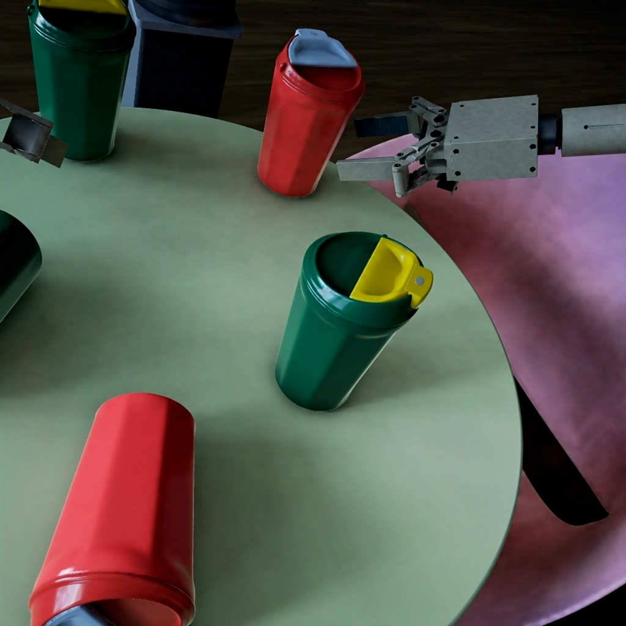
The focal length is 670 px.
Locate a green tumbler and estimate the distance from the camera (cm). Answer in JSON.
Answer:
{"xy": [90, 132], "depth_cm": 61.8}

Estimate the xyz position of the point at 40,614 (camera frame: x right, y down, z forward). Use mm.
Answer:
(-137, 151, 335)

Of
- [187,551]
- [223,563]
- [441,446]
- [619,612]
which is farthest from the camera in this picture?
[619,612]

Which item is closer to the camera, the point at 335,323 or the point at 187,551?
the point at 187,551

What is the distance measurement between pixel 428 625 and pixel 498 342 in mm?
289

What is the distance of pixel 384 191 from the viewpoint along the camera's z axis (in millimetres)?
921

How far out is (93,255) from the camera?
0.575 metres

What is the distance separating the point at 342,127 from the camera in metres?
0.645

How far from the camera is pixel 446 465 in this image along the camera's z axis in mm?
540

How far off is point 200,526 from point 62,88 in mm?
388

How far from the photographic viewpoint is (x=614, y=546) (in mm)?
629

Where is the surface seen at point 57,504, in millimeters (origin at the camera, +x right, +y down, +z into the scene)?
(-165, 124, 433)

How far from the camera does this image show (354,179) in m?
0.646

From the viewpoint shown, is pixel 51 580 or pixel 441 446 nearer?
pixel 51 580

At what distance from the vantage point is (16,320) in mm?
512

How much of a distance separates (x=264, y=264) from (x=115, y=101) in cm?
20.0

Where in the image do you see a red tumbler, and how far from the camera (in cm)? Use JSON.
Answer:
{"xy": [300, 124], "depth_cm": 62.8}

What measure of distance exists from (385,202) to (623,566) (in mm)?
429

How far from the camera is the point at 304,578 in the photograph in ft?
1.469
